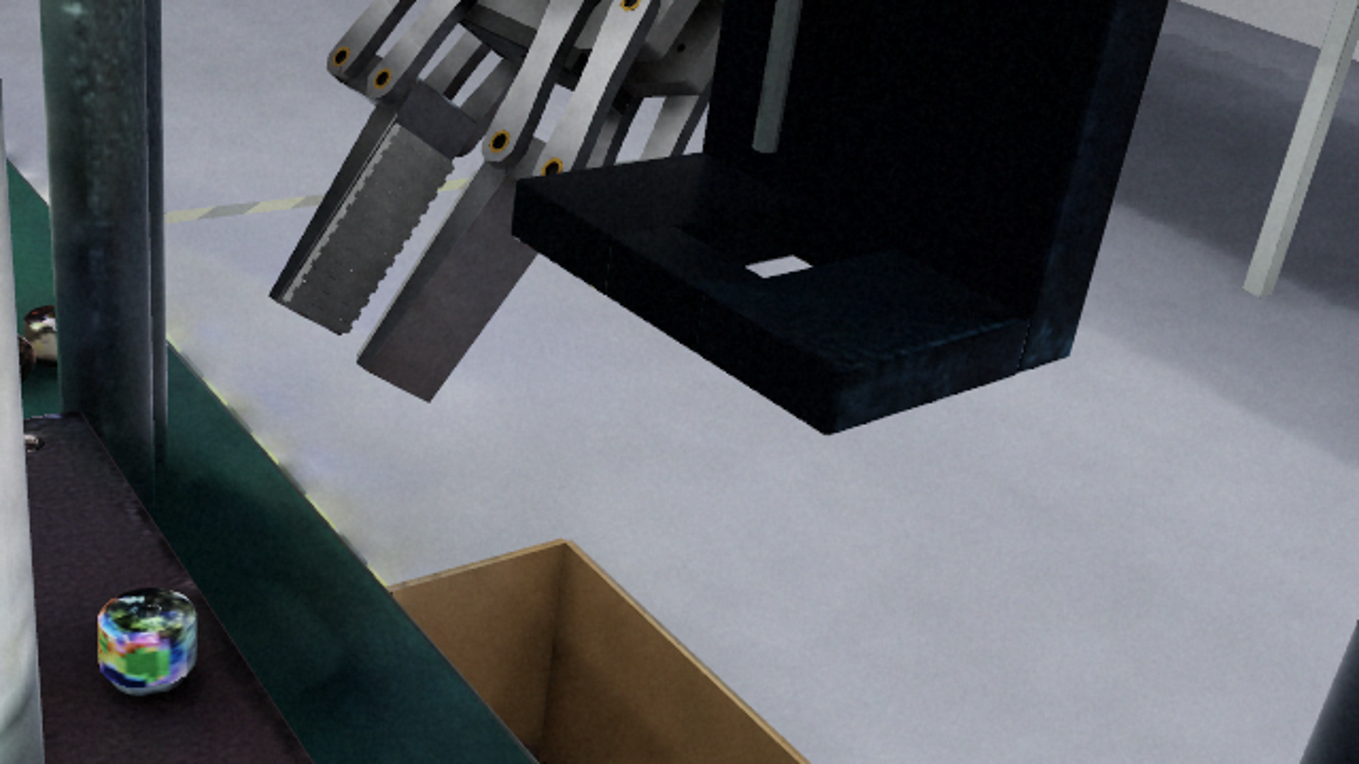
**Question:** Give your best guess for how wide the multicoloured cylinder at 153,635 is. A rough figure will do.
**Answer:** 2 cm wide.

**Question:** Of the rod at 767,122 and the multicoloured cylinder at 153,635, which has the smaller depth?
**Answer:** The rod is the nearer one.

